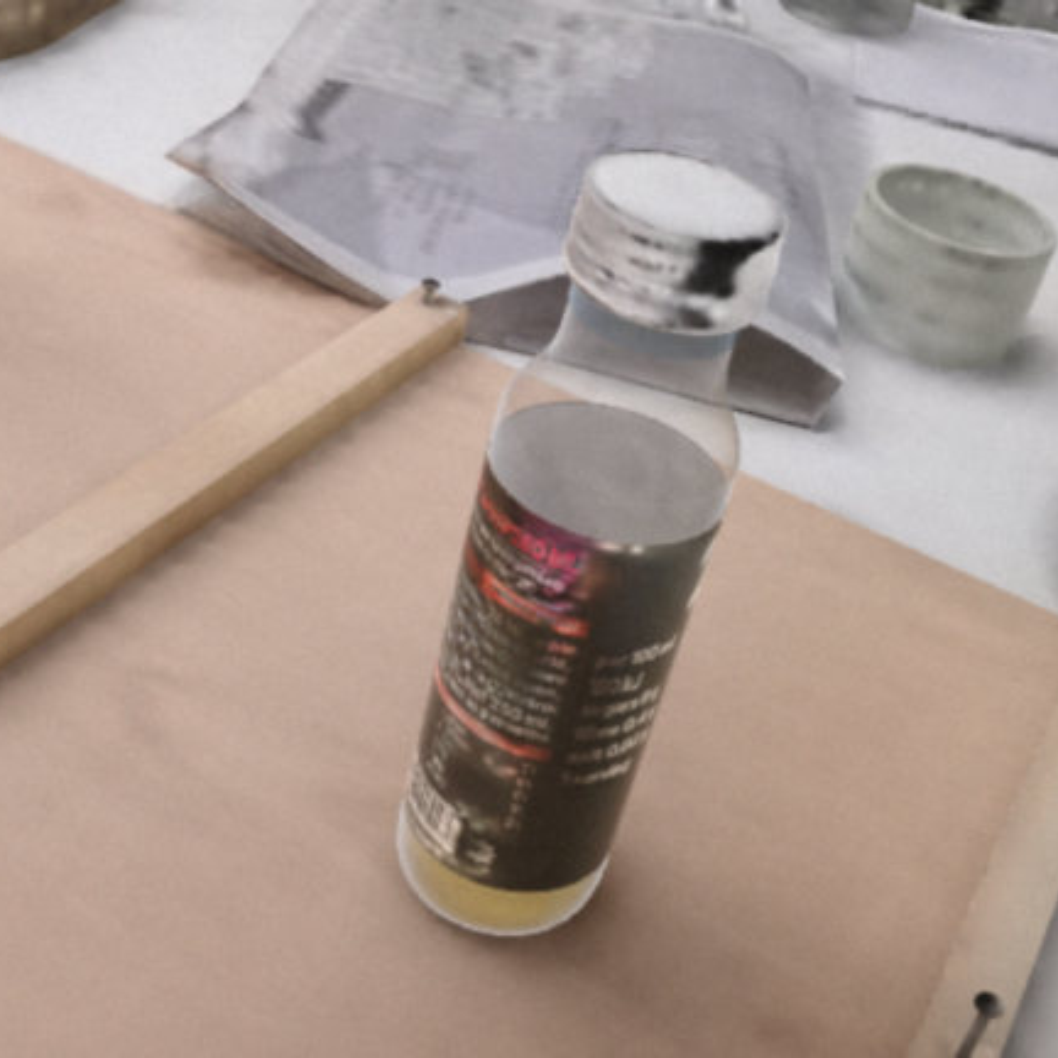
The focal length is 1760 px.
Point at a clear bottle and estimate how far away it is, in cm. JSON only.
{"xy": [491, 792], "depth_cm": 39.6}
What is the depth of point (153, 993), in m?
0.390
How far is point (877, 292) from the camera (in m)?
0.727
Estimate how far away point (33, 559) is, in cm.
47.6
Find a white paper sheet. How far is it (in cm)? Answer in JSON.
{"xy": [1010, 64], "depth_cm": 106.7}
